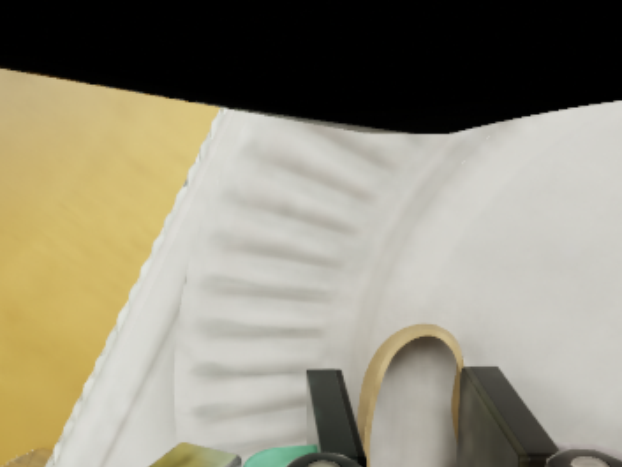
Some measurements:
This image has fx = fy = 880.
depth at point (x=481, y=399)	155 mm
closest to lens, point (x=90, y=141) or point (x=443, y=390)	point (x=443, y=390)
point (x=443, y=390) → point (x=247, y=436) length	41 mm
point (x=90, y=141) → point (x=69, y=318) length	72 mm
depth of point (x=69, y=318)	348 mm
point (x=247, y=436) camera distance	178 mm
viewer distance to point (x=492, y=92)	18 mm
